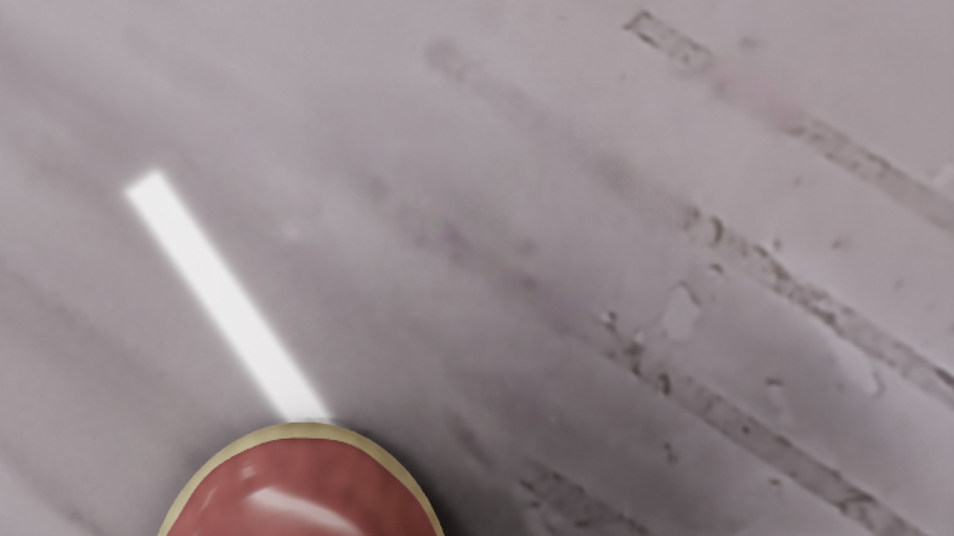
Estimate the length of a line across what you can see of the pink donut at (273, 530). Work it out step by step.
Real size: about 7.6 cm
Edges: (158, 534), (444, 534)
Apparent size = 444 - 158 = 286 px
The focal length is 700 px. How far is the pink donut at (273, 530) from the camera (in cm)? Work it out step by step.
Distance from the camera = focal length * real size / apparent size = 700 * 7.6 / 286 = 18.6 cm
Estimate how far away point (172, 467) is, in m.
0.210
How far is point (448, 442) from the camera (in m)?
0.210
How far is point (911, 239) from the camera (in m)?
0.217
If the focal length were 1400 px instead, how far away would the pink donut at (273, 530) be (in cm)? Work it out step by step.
Distance from the camera = focal length * real size / apparent size = 1400 * 7.6 / 286 = 37.2 cm
